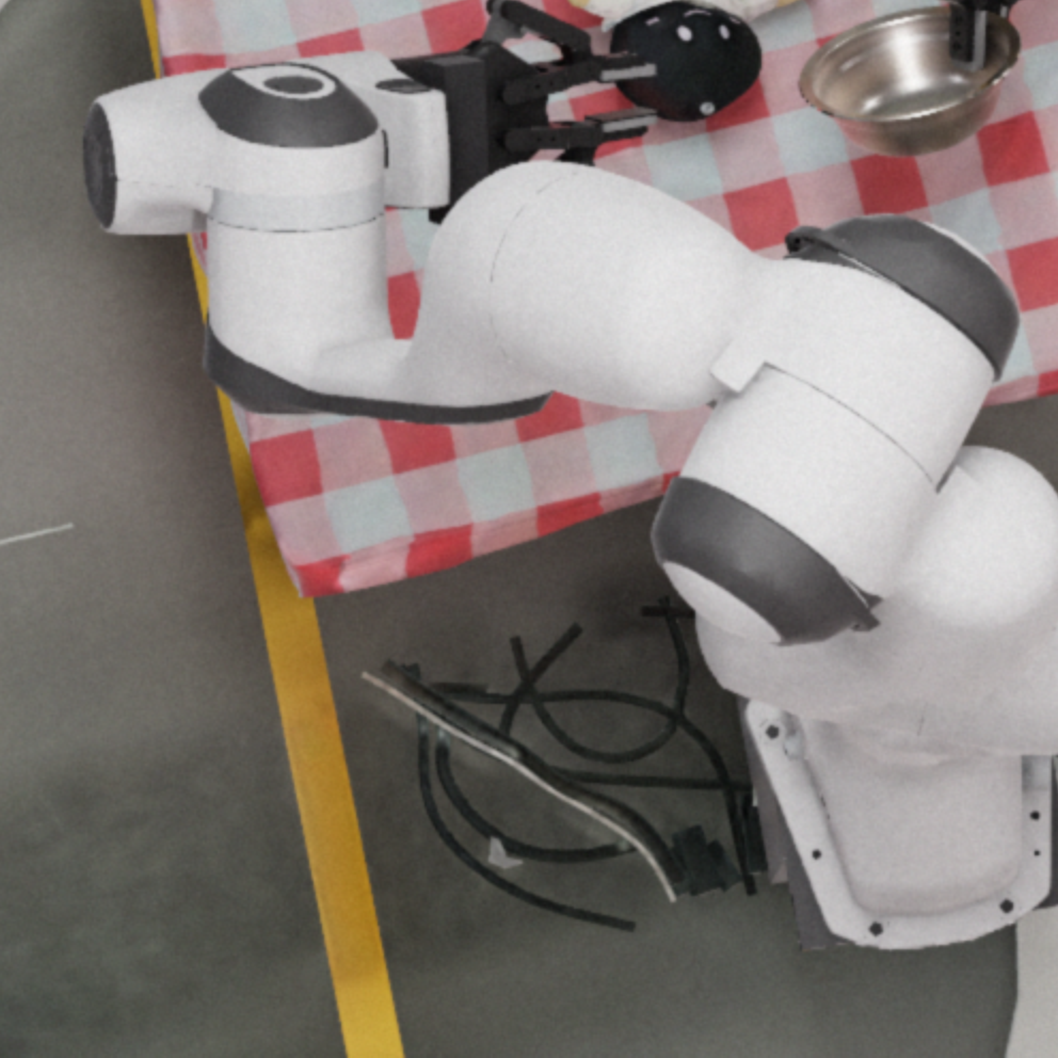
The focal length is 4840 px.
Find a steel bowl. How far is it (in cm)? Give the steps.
Pixel: (875, 65)
Edge pixels: (812, 107), (1019, 56)
Apparent span = √((1019 − 812)² + (107 − 56)²) = 213 px
Actual span ≈ 12.4 cm
Distance = focal length × actual span ÷ apparent span = 4840 × 12.4 ÷ 213 = 281.8 cm
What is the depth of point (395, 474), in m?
2.983
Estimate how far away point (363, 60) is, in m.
2.674
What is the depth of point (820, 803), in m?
2.923
